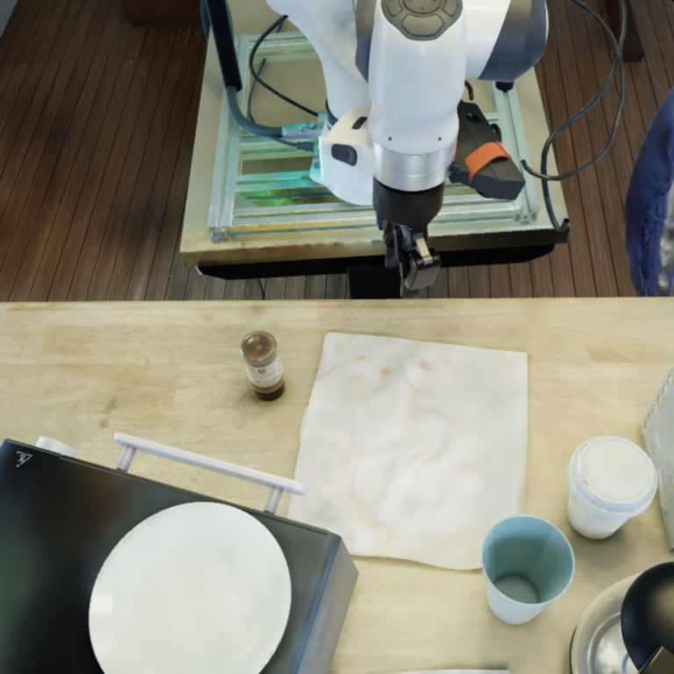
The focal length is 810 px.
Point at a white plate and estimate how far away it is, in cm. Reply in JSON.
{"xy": [160, 621], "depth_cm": 68.6}
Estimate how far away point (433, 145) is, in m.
0.751
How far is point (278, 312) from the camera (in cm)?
112.5
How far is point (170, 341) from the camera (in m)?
1.110
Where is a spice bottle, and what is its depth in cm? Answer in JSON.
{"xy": [271, 371], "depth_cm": 99.1}
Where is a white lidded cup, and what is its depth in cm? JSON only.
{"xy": [602, 476], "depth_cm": 82.9}
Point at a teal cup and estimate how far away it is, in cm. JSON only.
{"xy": [543, 557], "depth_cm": 84.1}
